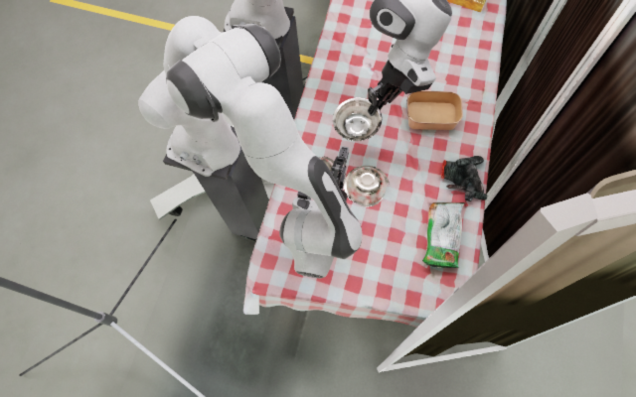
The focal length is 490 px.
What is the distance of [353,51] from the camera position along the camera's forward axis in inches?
63.71

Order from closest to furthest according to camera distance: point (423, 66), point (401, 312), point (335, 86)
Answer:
point (423, 66)
point (401, 312)
point (335, 86)

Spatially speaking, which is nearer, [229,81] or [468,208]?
[229,81]

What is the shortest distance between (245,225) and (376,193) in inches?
27.61

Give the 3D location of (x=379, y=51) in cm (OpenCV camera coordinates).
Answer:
(20.3, -49.1, 162.0)

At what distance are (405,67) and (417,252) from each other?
49.9 cm

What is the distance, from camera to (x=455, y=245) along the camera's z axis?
1319 mm

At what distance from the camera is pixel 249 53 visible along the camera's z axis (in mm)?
857

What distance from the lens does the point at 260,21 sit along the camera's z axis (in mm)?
1561

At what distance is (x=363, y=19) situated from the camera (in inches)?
65.85

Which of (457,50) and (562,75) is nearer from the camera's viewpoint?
(562,75)

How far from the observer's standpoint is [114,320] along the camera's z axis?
1671mm

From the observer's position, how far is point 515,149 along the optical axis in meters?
1.63

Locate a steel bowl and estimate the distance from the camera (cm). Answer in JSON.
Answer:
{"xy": [354, 123], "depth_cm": 136.0}

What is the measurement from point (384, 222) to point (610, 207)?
3.508 ft

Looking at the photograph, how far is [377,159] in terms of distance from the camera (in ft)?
4.80

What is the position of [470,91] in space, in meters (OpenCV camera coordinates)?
(0.484, -0.339, 1.543)

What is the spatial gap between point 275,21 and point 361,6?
322 millimetres

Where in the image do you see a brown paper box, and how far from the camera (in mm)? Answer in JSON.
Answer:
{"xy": [437, 112], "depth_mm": 1510}
